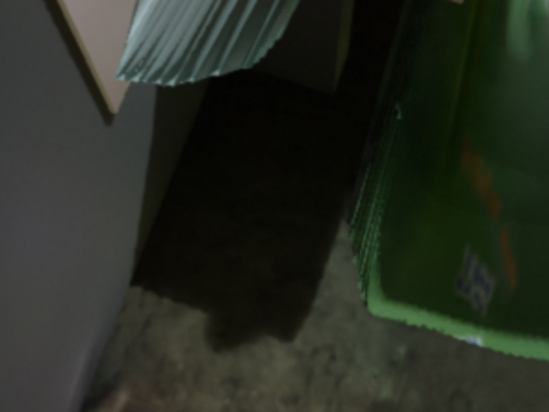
Operator: What's the as-the-crow-flies distance from the surface at (496, 208) to the surface at (242, 119)?
(A) 2 ft (B) 4 ft (C) 8 ft (D) 16 ft
Robot: A
Operator: What's the as-the-crow-flies distance from the surface at (41, 190) to the surface at (496, 347)?
(A) 2 ft (B) 8 ft (C) 1 ft (D) 4 ft
Robot: D
Operator: What's the as-the-crow-flies distance from the surface at (512, 219) to the surface at (8, 219)?
(A) 5 ft (B) 3 ft
Robot: B
